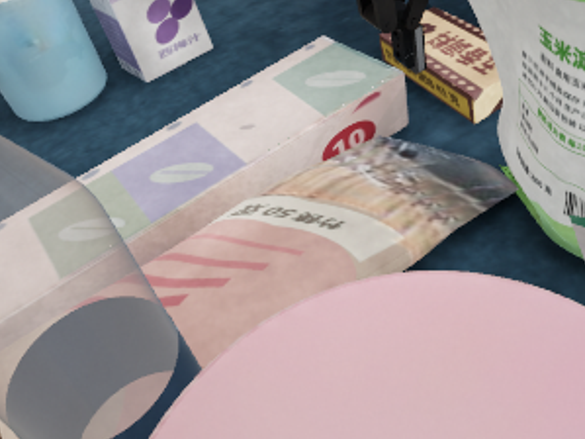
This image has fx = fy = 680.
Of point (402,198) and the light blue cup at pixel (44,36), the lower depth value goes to point (402,198).
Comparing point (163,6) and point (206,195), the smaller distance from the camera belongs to point (206,195).
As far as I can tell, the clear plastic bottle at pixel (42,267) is 175 mm from the camera.
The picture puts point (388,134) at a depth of 435 mm.
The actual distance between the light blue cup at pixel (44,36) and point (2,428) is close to 295 mm.
